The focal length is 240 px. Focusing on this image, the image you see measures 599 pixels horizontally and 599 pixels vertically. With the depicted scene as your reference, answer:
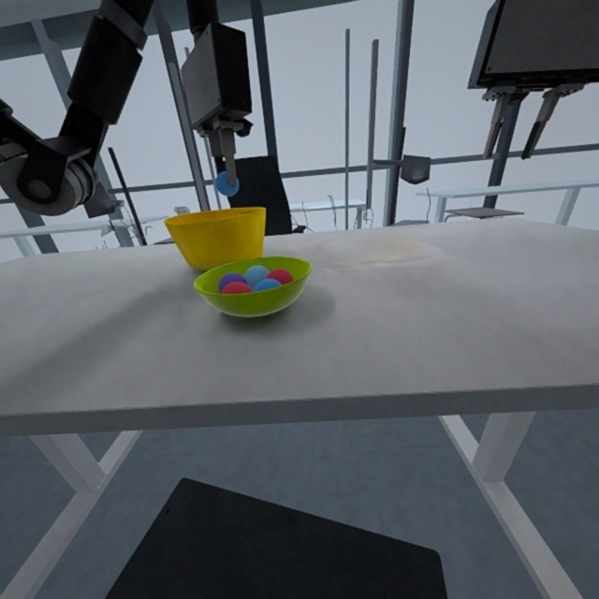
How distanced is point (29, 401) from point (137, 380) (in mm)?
84

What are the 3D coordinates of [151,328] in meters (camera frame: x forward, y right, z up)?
(0.296, -0.183, -0.036)

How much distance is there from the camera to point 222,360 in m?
0.229

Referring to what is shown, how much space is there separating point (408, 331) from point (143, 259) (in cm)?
67.3

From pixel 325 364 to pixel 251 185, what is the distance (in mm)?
1402

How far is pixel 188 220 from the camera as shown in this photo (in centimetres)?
55.8

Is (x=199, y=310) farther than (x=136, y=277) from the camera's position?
No

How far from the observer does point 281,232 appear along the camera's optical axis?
154.9cm

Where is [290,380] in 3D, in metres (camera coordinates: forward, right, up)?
(0.199, -0.007, -0.067)

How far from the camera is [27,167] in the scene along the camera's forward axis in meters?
0.246

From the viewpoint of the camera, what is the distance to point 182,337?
0.894ft

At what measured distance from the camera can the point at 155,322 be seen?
311mm

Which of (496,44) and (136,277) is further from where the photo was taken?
(136,277)

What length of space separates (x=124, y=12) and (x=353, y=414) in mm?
497

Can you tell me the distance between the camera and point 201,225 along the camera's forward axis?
42.5 cm

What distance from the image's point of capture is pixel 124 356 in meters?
0.249

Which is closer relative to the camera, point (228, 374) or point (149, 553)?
point (228, 374)
